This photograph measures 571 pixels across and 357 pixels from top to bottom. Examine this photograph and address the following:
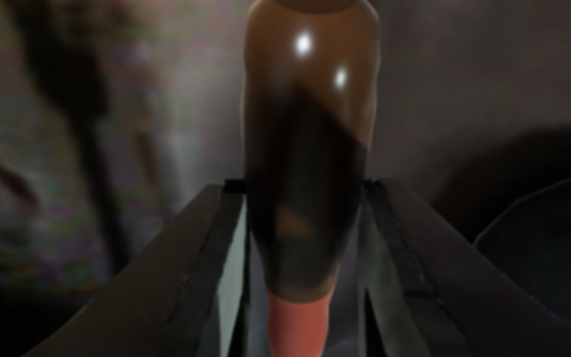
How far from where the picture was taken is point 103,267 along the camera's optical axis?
14.7cm

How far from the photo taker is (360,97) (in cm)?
6.4

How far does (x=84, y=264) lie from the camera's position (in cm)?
14.7

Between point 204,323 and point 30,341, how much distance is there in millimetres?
137

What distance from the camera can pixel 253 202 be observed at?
0.077 metres

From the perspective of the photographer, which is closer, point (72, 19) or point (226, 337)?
point (226, 337)

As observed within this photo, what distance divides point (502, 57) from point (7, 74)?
0.090 metres

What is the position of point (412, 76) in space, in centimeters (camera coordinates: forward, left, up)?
(11.6, -2.3, 1.9)

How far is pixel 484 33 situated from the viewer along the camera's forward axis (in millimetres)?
111

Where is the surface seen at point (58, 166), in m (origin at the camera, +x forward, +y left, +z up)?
(0.129, 0.046, 0.002)

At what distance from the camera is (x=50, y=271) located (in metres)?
0.148

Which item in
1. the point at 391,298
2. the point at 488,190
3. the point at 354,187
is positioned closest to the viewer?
the point at 391,298

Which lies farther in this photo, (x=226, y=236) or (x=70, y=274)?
(x=70, y=274)

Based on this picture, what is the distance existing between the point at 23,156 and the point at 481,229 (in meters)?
0.097

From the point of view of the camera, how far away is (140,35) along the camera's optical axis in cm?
11.1

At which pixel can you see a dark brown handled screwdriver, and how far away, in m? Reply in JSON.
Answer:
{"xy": [309, 150], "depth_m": 0.066}

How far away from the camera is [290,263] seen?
7.9 centimetres

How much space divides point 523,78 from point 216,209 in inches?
2.87
